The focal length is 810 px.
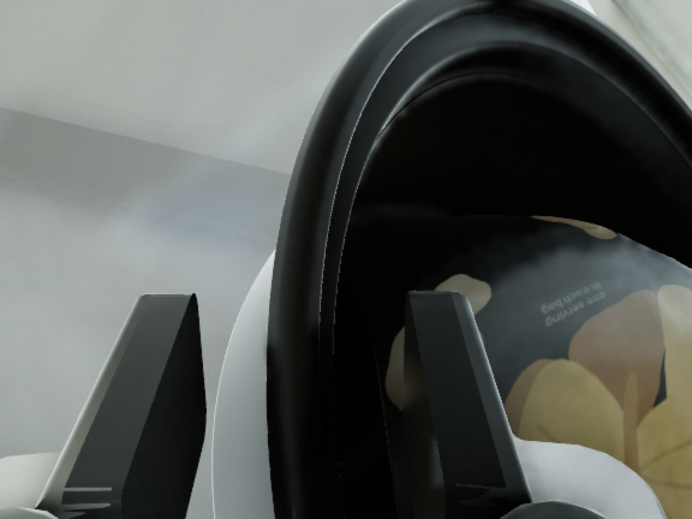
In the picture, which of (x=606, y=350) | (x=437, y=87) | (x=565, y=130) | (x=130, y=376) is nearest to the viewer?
(x=130, y=376)

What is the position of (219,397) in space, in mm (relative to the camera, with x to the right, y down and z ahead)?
(-22, 23, 137)

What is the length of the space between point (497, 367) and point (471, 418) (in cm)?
4.4

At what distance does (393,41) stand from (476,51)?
0.03 meters

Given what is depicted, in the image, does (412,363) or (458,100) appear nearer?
(412,363)

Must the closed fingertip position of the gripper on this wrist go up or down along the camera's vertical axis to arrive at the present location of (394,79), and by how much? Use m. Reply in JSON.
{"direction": "up", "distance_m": 0.040}

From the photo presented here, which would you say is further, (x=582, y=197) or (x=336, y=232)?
(x=582, y=197)

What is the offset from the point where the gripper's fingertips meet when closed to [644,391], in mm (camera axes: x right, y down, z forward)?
(49, 7, 19)

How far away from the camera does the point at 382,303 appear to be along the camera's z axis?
129 millimetres

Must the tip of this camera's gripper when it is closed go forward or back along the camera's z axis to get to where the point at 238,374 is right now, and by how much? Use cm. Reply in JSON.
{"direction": "forward", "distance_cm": 2.9}

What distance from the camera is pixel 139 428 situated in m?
0.07

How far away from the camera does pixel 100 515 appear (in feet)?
0.21

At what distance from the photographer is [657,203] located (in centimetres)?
20.3

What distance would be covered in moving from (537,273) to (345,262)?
3.4 centimetres

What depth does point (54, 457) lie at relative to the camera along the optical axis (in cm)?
7.3

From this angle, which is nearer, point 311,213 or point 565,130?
point 311,213

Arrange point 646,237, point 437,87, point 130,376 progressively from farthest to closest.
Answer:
point 646,237
point 437,87
point 130,376

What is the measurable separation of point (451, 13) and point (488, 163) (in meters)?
0.06

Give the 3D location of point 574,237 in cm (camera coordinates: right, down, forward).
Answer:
(4.5, -0.4, 15.9)

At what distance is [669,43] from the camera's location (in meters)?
0.34

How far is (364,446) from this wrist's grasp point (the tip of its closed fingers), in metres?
0.06

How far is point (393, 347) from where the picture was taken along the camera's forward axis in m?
0.12

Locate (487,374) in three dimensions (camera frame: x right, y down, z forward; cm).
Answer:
(1.4, 1.1, 8.0)

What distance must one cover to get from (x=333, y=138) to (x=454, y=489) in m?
0.05

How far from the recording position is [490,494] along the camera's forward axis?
6.5cm

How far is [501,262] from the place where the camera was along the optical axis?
5.55 inches

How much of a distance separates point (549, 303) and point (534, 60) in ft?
0.19
